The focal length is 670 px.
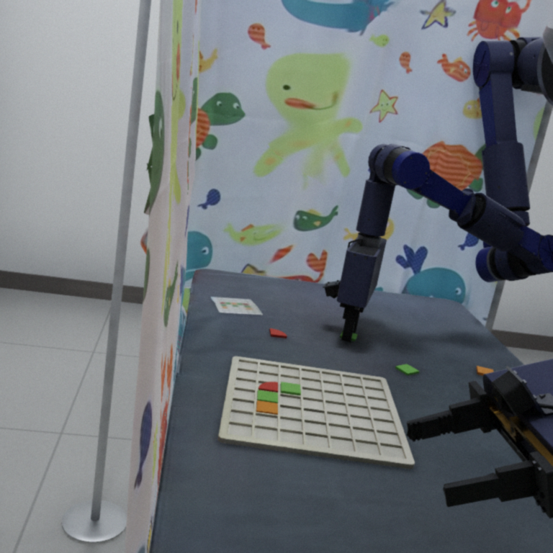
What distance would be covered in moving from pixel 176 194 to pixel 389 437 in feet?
1.279

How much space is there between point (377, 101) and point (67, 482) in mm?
1289

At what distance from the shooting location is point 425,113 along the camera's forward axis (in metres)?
1.310

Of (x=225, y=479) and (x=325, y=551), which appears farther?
(x=225, y=479)

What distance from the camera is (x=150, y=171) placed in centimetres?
39.3

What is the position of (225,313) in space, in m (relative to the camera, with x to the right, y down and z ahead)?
(-0.087, 0.063, 1.134)

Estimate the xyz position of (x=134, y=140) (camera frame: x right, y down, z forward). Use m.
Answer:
(-0.297, -0.285, 1.394)

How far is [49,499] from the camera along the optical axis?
1734 millimetres

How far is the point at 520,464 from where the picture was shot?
46.8 centimetres

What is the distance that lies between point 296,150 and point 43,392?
4.547 ft

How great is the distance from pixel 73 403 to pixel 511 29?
67.39 inches

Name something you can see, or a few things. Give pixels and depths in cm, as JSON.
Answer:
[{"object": "pattern card", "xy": [231, 302], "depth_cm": 118.4}, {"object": "grid board", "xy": [351, 433], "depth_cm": 80.1}, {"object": "curtain", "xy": [161, 256], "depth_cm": 45.4}]

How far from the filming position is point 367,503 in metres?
0.680

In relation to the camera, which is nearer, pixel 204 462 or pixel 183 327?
pixel 204 462

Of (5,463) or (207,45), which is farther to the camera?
(5,463)

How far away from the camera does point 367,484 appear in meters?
0.712

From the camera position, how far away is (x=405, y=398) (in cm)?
93.1

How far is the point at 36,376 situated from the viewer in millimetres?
2340
